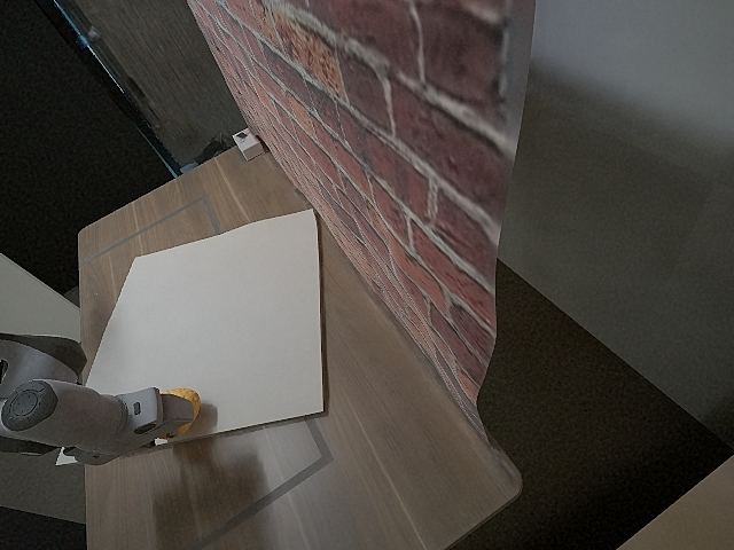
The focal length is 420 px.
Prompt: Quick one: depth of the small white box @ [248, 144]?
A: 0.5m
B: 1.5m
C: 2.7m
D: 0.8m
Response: B: 1.5m

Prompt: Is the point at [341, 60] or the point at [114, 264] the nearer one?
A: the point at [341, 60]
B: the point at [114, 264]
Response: A: the point at [341, 60]

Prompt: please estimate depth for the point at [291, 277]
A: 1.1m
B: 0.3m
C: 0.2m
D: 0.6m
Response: A: 1.1m

